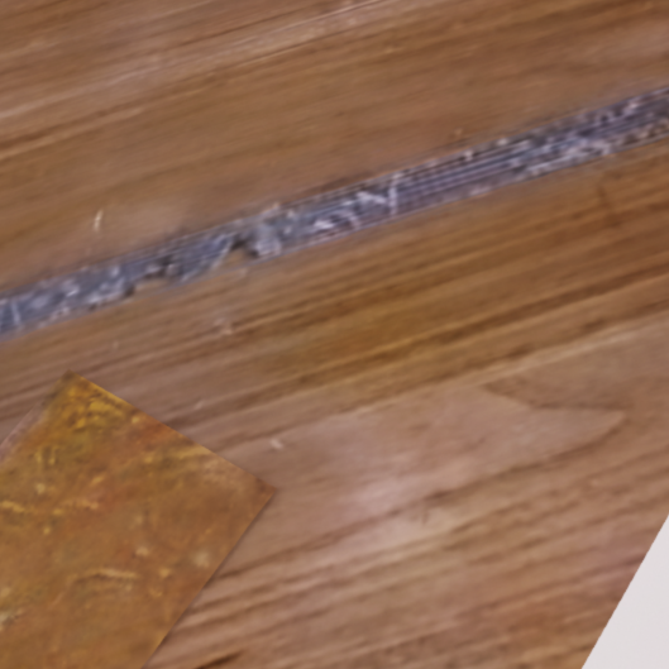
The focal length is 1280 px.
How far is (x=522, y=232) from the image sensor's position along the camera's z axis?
14.77 inches

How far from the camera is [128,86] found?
0.467m

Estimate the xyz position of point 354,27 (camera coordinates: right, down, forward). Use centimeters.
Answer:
(0.7, -11.0, 45.4)

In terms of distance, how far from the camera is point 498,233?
0.377 metres

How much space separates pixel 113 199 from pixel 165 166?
0.020 meters

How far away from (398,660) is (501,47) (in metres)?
0.214

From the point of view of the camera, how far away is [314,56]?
1.476 feet

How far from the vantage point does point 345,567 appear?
0.326m

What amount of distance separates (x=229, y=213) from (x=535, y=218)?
0.329 feet

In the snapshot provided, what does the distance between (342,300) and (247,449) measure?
0.175ft

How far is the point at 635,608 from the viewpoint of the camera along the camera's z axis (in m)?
0.211

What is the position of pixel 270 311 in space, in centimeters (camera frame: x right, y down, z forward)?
(-1.9, -0.7, 38.4)

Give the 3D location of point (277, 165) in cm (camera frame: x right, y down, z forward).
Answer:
(-1.9, -5.6, 42.1)

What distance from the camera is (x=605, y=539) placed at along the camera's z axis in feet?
1.019

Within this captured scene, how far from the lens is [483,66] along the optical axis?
0.423m

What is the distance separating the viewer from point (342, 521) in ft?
1.097
